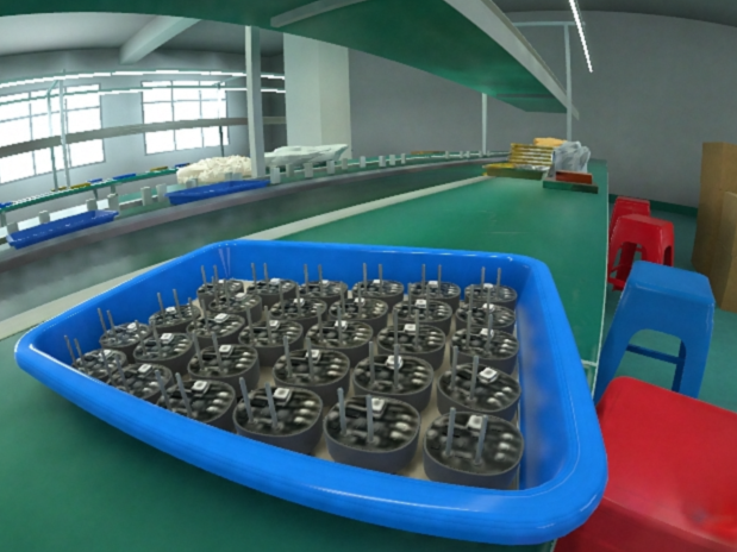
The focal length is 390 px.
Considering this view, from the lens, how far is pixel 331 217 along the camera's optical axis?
0.47 metres

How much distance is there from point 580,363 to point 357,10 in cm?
122.2

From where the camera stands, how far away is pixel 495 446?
0.303 feet

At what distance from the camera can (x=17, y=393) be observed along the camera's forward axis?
12.7 centimetres

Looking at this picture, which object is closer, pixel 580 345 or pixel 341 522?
pixel 341 522

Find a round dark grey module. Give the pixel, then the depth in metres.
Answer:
(311, 376), 0.126 metres

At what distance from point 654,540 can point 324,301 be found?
0.41 m

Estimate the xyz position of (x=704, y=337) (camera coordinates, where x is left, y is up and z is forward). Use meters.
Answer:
(-0.852, -0.154, 0.720)

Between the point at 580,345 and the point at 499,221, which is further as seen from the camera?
the point at 499,221

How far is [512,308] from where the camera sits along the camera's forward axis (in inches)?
7.26

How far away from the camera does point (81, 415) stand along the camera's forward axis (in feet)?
0.39

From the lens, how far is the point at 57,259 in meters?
0.41

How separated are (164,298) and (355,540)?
0.18 metres

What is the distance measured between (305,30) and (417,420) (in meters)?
1.42

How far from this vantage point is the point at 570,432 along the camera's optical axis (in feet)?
0.25

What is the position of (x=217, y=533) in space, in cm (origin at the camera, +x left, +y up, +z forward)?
(4.0, -6.8, 8.1)

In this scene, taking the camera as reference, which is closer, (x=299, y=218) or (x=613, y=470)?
(x=613, y=470)

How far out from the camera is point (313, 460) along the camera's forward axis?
0.246 ft
